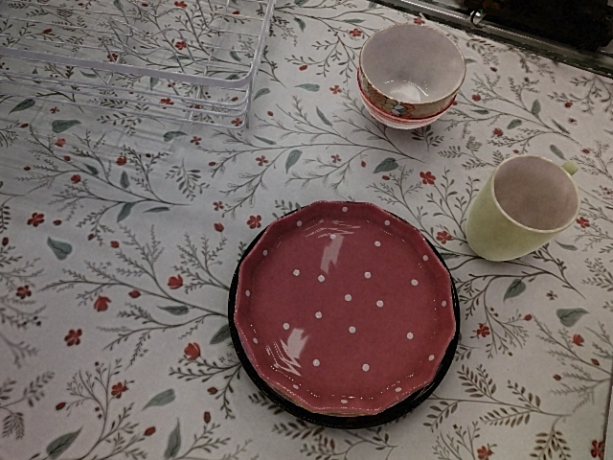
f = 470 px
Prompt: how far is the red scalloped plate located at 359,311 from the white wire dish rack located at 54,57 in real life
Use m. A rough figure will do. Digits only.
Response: 0.38

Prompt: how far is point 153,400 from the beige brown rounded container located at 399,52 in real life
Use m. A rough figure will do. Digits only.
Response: 0.46

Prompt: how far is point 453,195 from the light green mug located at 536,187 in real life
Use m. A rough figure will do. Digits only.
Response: 0.09

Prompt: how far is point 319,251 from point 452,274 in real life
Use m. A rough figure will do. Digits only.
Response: 0.15

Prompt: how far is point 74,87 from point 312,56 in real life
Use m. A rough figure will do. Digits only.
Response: 0.30

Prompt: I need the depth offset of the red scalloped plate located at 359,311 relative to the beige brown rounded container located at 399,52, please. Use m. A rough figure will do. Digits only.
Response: -0.13

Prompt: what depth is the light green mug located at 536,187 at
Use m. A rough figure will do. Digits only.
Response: 0.47

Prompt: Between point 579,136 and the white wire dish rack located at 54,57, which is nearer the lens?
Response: white wire dish rack located at 54,57

